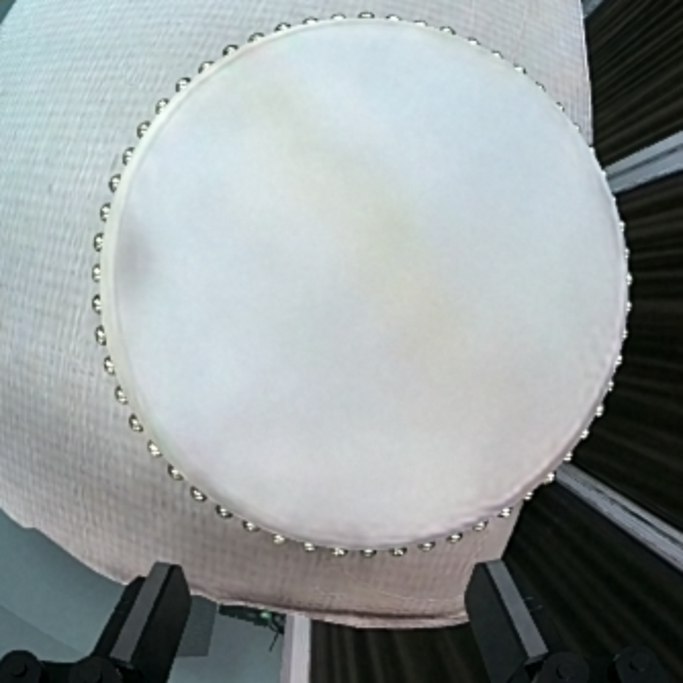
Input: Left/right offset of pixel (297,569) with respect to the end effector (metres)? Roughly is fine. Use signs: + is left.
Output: 0.02
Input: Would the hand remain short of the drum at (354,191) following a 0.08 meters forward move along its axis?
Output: No
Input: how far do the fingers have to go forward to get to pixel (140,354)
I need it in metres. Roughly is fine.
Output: 0.03
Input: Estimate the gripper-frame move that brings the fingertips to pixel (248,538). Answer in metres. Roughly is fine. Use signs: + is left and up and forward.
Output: 0.06, -0.11, 0.13
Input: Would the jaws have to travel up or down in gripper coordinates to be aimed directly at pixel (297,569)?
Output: down
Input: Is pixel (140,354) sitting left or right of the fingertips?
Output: left
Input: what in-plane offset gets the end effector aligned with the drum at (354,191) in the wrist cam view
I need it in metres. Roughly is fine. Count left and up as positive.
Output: -0.01, 0.11
